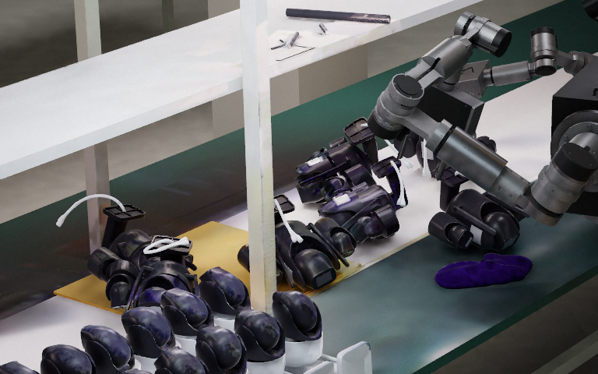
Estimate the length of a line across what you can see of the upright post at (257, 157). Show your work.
Real span ≈ 5.0 cm
Edges: (246, 158), (272, 157)
Apparent span = √((272 - 246)² + (158 - 157)²) = 26 px
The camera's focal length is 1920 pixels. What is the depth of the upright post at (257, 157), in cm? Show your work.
Depth = focal length · real span / apparent span = 1920 · 5.0 / 26 = 369.2 cm
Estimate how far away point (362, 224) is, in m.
3.984
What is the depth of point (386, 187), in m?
4.417
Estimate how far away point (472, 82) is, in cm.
416.6
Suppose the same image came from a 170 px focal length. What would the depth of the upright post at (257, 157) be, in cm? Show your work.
Depth = focal length · real span / apparent span = 170 · 5.0 / 26 = 32.7 cm
